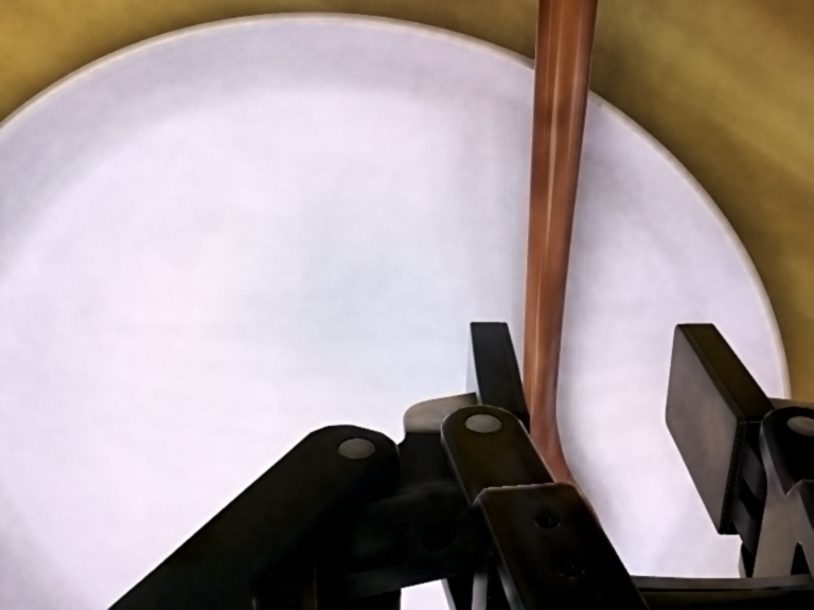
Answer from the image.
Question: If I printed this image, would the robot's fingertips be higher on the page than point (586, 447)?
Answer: yes

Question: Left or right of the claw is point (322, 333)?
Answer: left

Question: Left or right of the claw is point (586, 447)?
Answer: right

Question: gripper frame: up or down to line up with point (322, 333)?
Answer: down

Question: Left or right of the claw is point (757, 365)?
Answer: right

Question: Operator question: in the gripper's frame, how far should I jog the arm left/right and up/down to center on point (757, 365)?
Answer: right: 0.056 m, then down: 0.026 m

